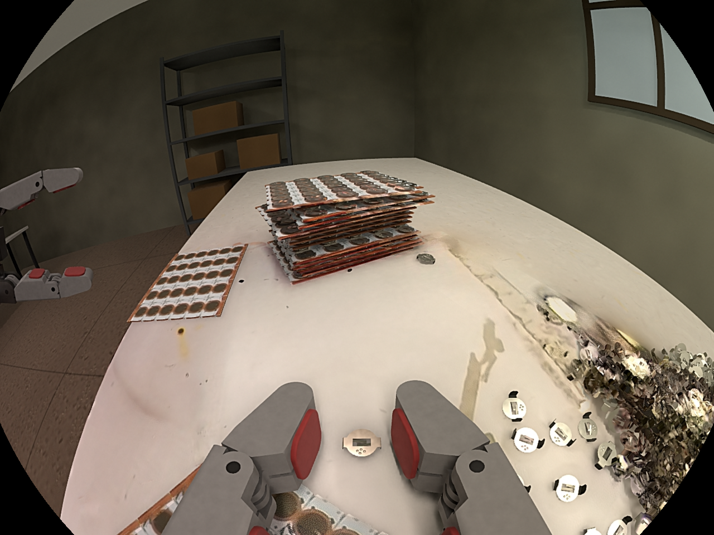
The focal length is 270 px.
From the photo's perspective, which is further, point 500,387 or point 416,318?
point 416,318

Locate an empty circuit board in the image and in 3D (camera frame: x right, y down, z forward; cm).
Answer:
(197, 295), at (-16.7, 2.9, 24.6)

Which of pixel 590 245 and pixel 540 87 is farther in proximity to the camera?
pixel 540 87

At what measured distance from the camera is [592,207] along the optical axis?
986 mm

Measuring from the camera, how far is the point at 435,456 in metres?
0.08

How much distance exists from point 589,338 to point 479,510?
20.7cm

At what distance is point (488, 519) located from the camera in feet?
0.16

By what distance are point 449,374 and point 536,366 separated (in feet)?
0.23

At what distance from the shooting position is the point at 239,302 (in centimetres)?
23.9

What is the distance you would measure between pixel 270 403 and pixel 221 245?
0.30 m

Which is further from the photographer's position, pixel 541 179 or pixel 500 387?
pixel 541 179

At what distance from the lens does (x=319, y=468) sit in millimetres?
112

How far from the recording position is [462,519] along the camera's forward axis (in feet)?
0.17

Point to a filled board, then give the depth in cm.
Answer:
(310,188), 27.2 cm

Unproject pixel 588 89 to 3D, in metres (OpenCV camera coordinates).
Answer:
(1.145, -0.880, 0.755)

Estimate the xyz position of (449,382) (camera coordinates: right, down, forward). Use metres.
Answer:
(0.061, 0.075, 0.159)

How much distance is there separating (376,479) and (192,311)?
0.21 meters

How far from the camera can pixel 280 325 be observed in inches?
8.34

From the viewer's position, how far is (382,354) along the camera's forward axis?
18.4 cm
